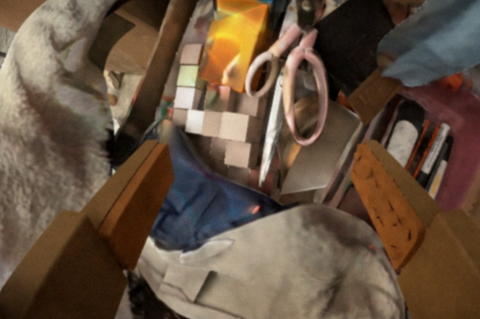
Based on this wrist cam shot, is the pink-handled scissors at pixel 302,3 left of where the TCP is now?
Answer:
No
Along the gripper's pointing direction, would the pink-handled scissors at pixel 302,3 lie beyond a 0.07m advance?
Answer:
Yes
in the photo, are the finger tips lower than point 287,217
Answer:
No
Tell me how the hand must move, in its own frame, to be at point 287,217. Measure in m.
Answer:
right: 0.018 / down: 0.087 / forward: 0.064
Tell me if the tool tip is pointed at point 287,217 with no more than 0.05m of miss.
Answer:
No
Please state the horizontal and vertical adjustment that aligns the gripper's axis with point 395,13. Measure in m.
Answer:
right: 0.148 / up: 0.066
